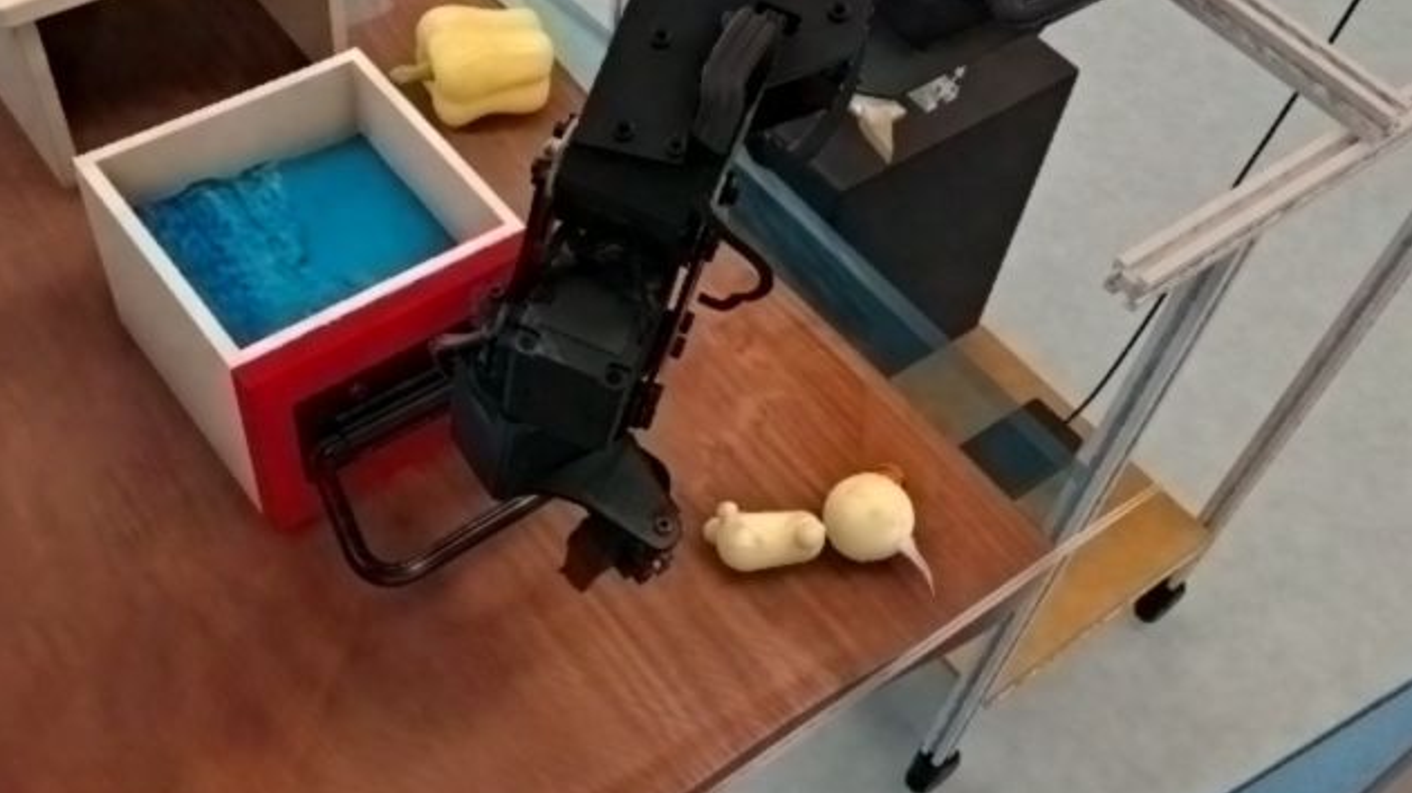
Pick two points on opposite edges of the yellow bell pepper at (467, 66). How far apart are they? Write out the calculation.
Physical span: about 5.9 cm
Opposite edges: (416, 66), (550, 66)
Span in pixels = 550 - 416 = 134 px
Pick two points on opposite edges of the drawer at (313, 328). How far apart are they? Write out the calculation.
Physical span: about 14.1 cm
Opposite edges: (185, 407), (508, 210)
Span in pixels = sqrt((508 - 185)^2 + (407 - 210)^2) = 378 px
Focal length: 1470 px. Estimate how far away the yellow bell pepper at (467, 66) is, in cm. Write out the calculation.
Distance = focal length * physical span / span in pixels = 1470 * 5.9 / 134 = 64.7 cm
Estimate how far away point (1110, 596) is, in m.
1.211
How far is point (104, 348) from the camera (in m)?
0.575
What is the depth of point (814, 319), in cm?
61.7
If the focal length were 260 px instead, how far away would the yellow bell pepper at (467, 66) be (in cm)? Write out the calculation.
Distance = focal length * physical span / span in pixels = 260 * 5.9 / 134 = 11.4 cm
